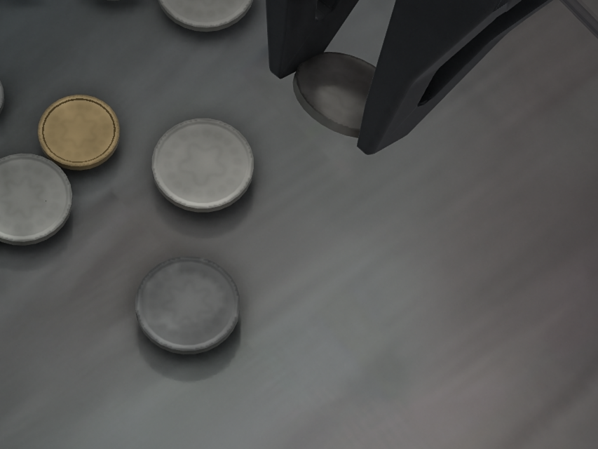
Operator: Would a 0.01 m slot accommodate the brass coin at x=97, y=128 widthwise?
A) No B) Yes
Robot: A)
